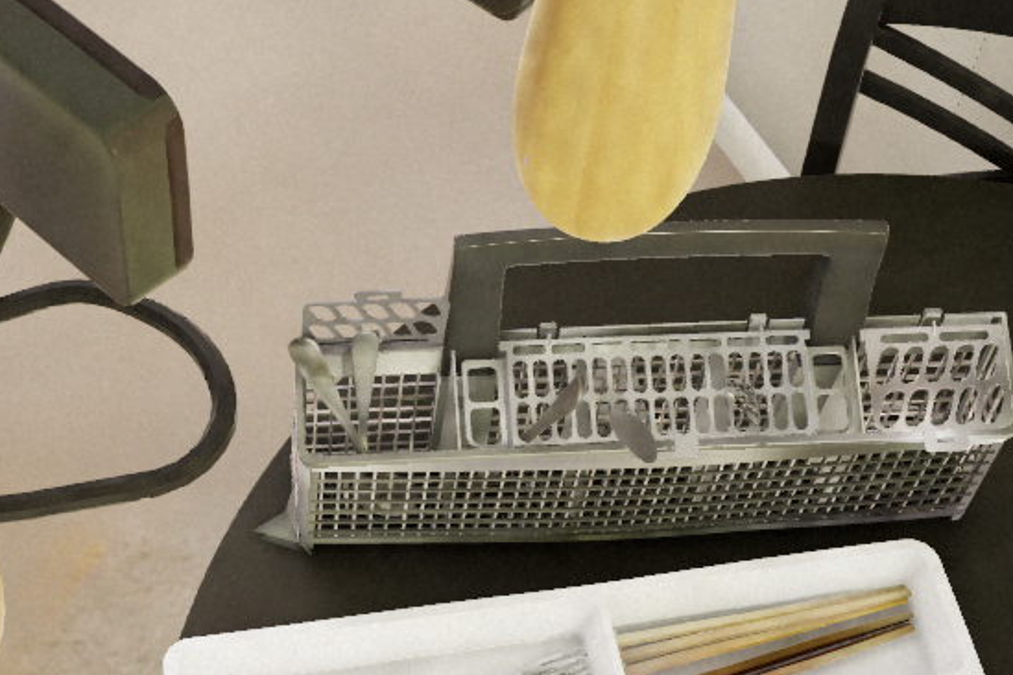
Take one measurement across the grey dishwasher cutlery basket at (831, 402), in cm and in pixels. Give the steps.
Real size: about 46.1 cm
Opposite edges: (293, 397), (1012, 362)
Size in the image = sqrt((1012 - 293)^2 + (397 - 362)^2) = 720 px
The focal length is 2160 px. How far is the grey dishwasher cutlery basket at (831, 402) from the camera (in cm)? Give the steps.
Distance from the camera = focal length * real size / size in the image = 2160 * 46.1 / 720 = 138.3 cm
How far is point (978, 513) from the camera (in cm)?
146.2
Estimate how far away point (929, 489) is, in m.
1.414
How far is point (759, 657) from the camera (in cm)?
138.5
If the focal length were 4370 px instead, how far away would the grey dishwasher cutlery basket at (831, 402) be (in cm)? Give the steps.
Distance from the camera = focal length * real size / size in the image = 4370 * 46.1 / 720 = 279.8 cm
